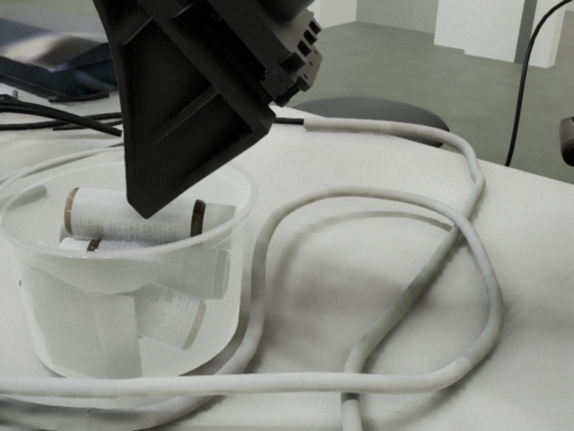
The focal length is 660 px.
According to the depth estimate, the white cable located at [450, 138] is 56.3 cm from the camera.
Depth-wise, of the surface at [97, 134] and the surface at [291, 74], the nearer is the surface at [291, 74].
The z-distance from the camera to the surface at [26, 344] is 31.4 cm.
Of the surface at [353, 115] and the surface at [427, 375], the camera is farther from the surface at [353, 115].
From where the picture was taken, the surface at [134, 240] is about 30.6 cm away.
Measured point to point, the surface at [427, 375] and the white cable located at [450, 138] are 32.9 cm apart.
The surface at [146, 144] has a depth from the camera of 26.7 cm.
